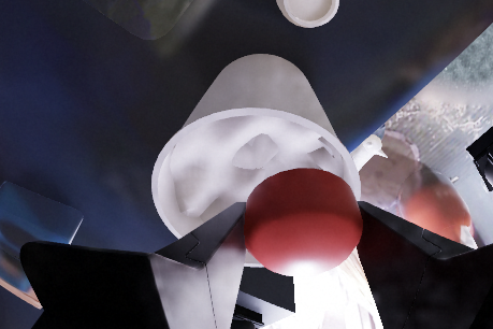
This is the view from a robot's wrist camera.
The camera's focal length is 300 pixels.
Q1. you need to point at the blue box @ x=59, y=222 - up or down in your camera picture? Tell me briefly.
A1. Go down to aim at the blue box @ x=59, y=222.

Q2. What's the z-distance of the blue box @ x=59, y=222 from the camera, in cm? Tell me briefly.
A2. The camera is 32.4 centimetres from the blue box @ x=59, y=222.

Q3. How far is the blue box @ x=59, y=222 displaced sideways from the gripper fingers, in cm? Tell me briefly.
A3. 28.9 centimetres left, more or less.

